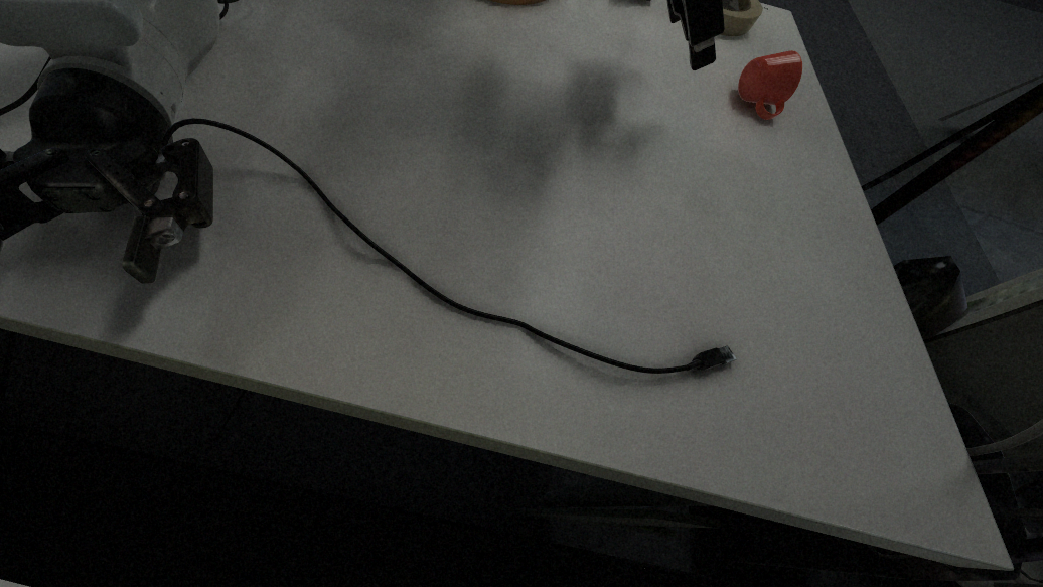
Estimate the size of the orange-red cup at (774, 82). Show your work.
Real span ≈ 6.3 cm
Edges: (747, 64), (793, 94)
Apparent span = √((793 - 747)² + (94 - 64)²) = 55 px
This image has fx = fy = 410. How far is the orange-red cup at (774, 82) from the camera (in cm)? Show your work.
Depth = focal length × real span / apparent span = 410 × 6.3 / 55 = 47.0 cm
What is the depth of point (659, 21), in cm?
58.0
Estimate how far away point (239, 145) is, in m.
0.36
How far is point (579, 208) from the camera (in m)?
0.38
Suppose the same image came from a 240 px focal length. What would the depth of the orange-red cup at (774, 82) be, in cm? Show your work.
Depth = focal length × real span / apparent span = 240 × 6.3 / 55 = 27.5 cm
